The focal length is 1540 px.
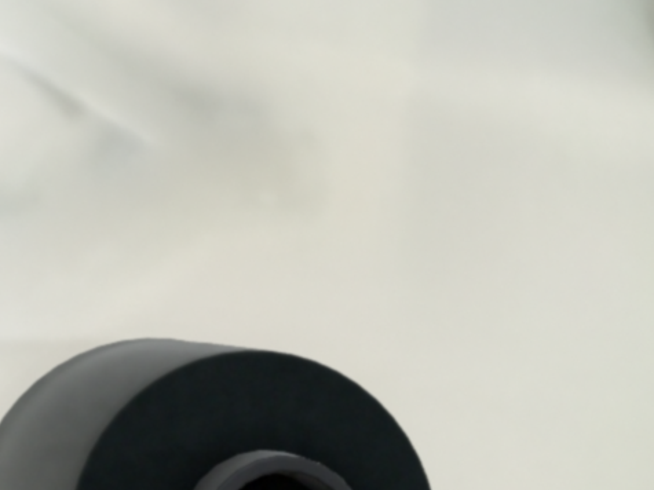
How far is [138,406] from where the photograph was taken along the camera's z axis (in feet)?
0.664

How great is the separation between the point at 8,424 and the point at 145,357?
0.171 feet

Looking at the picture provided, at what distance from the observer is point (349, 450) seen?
207 millimetres

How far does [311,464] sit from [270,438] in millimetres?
12

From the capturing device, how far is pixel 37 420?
251mm

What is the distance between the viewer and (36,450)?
23.7 cm

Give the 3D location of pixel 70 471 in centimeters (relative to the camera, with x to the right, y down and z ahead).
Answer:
(-3.5, 3.1, 20.7)

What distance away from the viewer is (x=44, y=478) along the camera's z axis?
0.222m

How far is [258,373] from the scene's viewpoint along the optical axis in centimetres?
20.6

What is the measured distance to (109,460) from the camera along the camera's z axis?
200mm

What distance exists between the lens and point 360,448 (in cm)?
20.7

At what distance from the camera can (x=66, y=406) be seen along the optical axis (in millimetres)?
238

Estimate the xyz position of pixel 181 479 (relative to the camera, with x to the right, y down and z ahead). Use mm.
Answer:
(-19, 30, 200)

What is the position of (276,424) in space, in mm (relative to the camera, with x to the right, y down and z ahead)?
(-7, 24, 204)

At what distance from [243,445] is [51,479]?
0.032 meters
